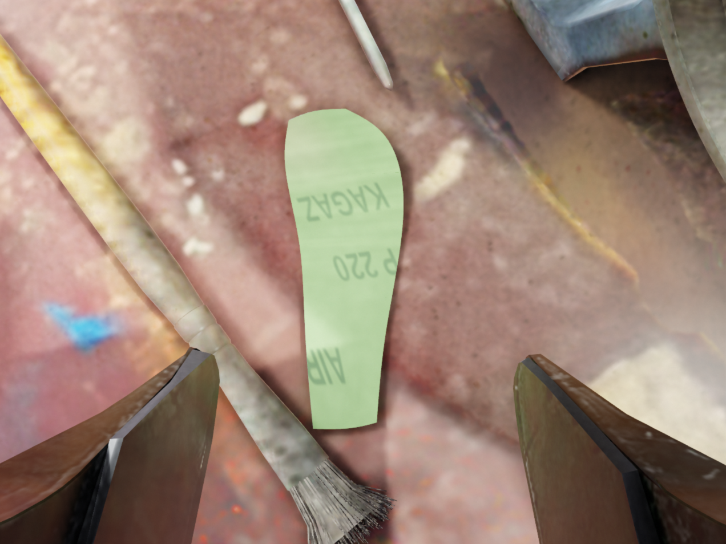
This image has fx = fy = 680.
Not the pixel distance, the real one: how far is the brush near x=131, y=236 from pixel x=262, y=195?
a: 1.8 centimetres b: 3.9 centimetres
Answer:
b
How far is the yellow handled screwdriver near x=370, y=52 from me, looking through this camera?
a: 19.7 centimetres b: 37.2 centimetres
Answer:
a
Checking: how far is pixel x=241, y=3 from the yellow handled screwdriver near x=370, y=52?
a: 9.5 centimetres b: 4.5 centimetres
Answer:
b
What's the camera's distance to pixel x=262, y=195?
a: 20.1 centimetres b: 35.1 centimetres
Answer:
a
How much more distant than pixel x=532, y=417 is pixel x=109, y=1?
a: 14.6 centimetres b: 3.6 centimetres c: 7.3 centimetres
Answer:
c
